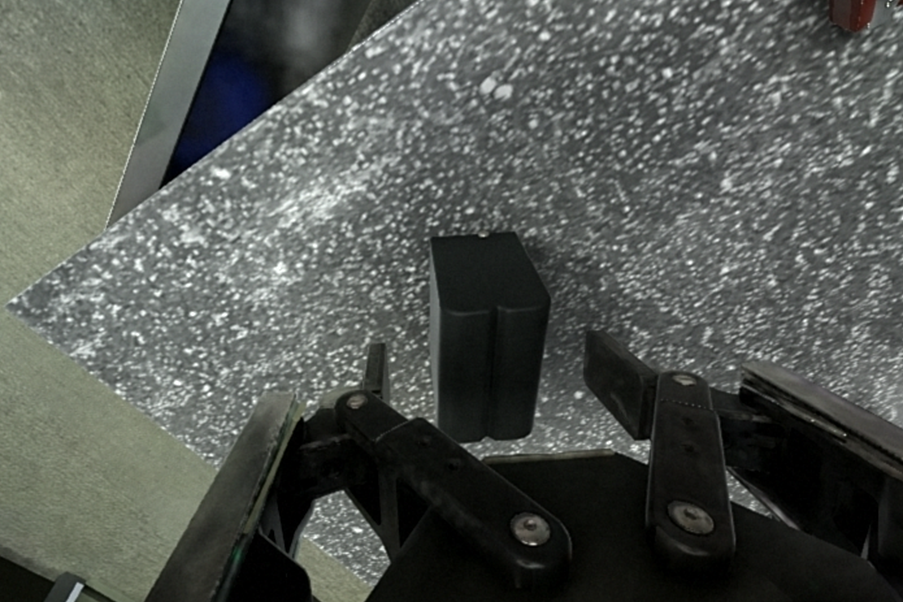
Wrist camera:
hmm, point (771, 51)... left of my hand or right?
From what I can see, right.
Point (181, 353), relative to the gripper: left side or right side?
Left, judging by the image.
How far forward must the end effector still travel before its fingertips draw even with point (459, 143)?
Around 3.8 centimetres forward.
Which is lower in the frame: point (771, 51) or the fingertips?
The fingertips are lower in the frame.
